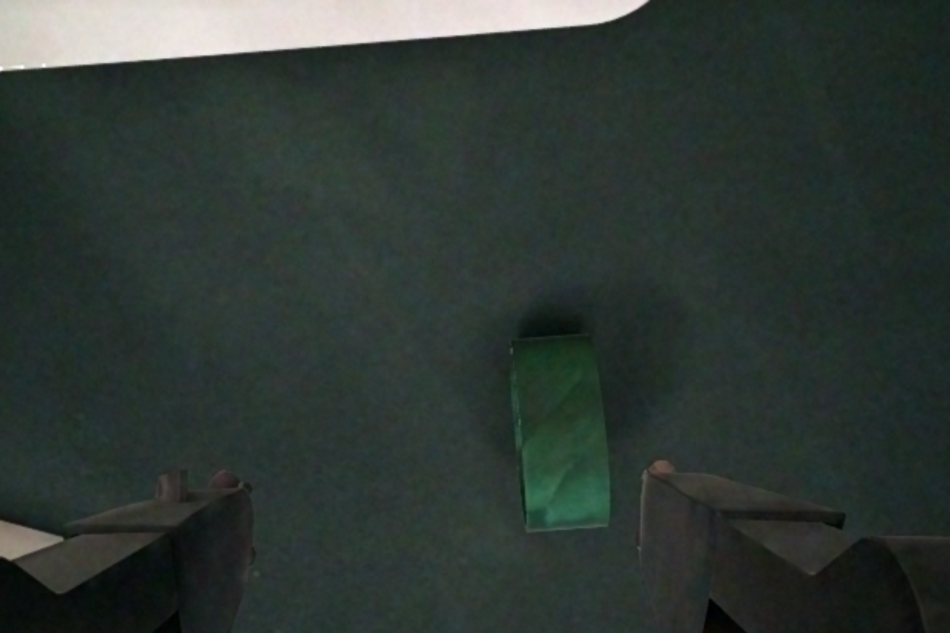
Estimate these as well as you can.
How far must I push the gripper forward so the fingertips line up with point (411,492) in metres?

0.156 m

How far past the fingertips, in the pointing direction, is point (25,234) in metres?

0.133 m

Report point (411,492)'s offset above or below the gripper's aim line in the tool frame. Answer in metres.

0.057 m down

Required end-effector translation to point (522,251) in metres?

0.016 m to the right, 0.013 m up and 0.130 m forward

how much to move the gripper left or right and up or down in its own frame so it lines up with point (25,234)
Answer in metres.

0.100 m to the left and 0.016 m up

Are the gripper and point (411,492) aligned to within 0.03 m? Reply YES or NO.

NO

